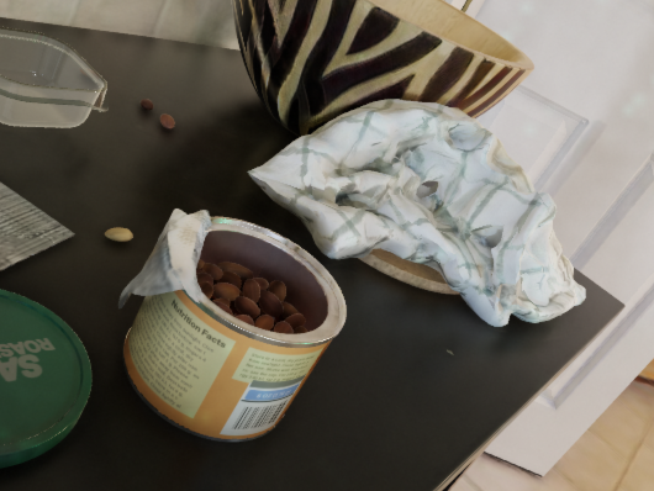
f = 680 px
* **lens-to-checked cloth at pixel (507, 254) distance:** 48 centimetres.
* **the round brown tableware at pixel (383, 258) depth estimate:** 50 centimetres.
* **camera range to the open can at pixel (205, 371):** 28 centimetres.
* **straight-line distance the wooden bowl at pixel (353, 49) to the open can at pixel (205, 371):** 33 centimetres.
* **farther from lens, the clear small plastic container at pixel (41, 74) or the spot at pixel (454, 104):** The spot at pixel (454, 104).
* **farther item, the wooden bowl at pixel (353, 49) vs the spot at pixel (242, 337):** The wooden bowl at pixel (353, 49).
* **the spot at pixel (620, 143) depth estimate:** 129 centimetres.
